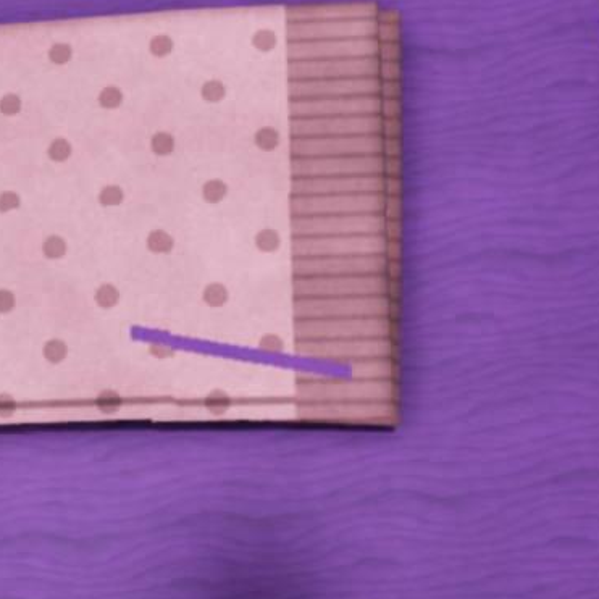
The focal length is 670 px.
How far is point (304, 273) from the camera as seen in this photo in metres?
0.23

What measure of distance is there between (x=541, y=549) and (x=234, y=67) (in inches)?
7.68

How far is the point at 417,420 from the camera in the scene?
9.52 inches

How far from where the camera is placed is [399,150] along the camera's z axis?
0.829 ft

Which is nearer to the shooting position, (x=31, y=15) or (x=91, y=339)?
(x=91, y=339)

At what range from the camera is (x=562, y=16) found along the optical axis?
0.942 feet

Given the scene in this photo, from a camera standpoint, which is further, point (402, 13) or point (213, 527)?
point (402, 13)

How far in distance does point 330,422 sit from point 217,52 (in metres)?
0.13

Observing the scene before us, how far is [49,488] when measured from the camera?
220 mm

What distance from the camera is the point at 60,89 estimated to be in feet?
0.79

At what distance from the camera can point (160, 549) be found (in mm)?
219

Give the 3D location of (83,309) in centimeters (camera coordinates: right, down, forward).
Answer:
(-7.3, 0.3, 22.1)

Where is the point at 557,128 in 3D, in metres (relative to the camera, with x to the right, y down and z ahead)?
(0.089, -0.058, 0.276)

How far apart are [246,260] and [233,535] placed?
0.09 m

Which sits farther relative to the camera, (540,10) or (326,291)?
(540,10)

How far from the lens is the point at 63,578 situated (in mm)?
212
